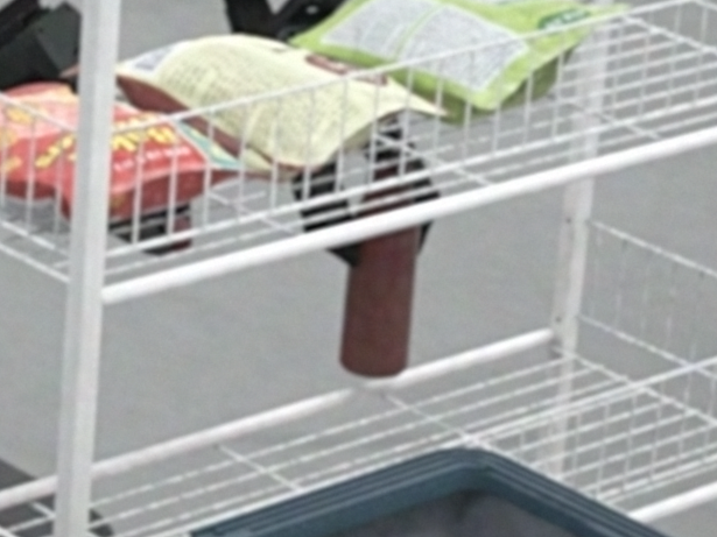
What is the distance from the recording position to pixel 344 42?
8.563 feet

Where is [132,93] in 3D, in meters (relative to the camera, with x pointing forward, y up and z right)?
(2.503, 0.109, -0.142)

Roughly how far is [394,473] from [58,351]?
2718 mm

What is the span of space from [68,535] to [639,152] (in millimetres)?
483

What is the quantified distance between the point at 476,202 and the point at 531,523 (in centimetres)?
74.9

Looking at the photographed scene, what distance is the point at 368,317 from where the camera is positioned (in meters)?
2.779

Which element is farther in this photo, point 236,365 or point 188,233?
point 236,365

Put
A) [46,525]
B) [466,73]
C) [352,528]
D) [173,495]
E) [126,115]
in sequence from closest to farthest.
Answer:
[352,528]
[126,115]
[466,73]
[46,525]
[173,495]

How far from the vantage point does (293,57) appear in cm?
250.0

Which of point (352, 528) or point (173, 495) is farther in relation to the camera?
point (173, 495)

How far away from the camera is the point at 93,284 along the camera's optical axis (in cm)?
224.2

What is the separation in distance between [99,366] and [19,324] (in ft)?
0.470

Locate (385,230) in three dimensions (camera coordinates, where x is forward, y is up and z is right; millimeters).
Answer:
(2399, 23, 16)

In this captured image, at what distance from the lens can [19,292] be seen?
4.555 m

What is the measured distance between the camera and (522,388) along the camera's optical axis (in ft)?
14.424

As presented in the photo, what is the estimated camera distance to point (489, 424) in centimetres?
429.6

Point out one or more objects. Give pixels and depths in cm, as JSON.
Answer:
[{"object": "teal basket", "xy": [435, 529], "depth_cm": 173.2}]

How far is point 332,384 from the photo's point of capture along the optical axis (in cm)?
436.8
